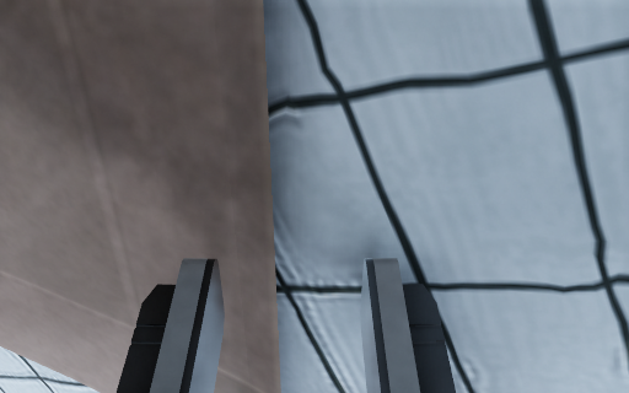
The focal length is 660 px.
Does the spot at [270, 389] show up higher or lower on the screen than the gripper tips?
Lower
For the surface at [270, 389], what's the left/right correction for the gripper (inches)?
0.3 left
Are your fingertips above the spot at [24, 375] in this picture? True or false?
True
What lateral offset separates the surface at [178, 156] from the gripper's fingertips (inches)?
1.0 left
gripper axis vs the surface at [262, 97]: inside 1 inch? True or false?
False
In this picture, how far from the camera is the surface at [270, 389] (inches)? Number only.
7.0
